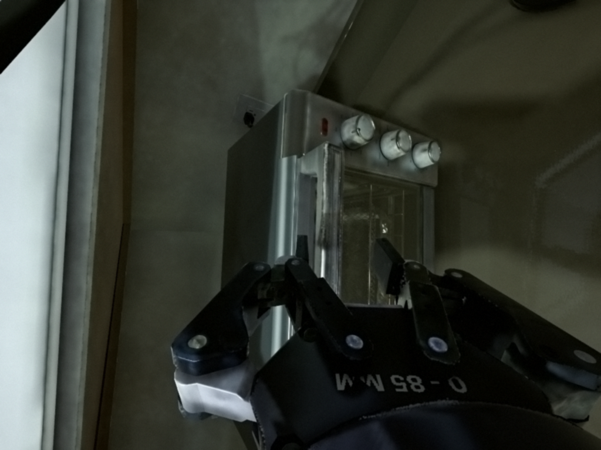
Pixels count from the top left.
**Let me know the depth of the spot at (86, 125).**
12.8 cm.

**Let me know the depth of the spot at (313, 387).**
6.5 cm.

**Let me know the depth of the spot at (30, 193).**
10.5 cm.

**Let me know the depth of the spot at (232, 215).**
41.1 cm.

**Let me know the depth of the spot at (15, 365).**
10.6 cm.

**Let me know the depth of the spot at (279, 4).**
40.0 cm.

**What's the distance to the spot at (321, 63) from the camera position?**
49.3 cm.

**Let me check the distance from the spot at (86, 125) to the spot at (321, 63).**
49.0 cm.

